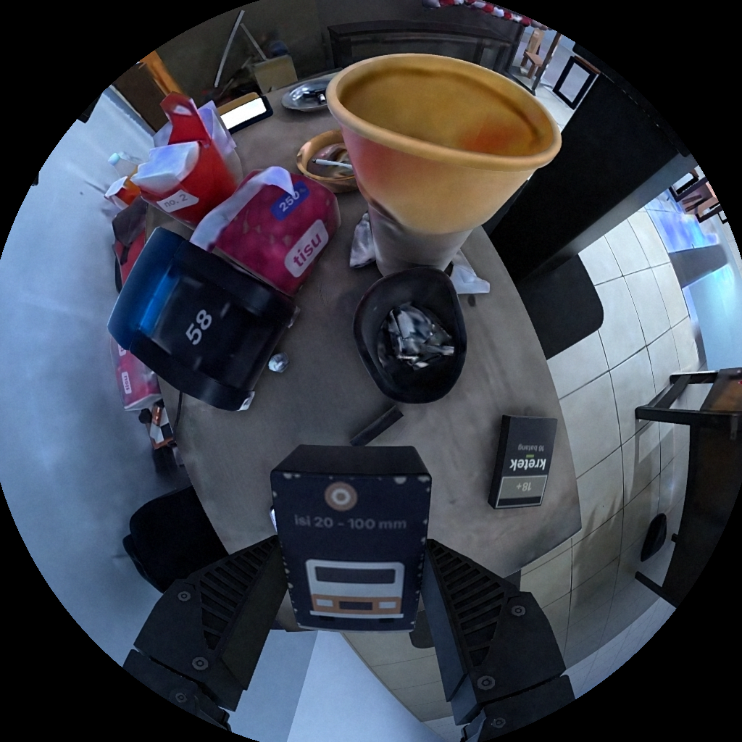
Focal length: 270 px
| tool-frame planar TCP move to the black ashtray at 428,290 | 5.2 cm right and 14.5 cm up |
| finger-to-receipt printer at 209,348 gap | 17.4 cm |
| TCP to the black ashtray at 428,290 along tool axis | 9.6 cm |
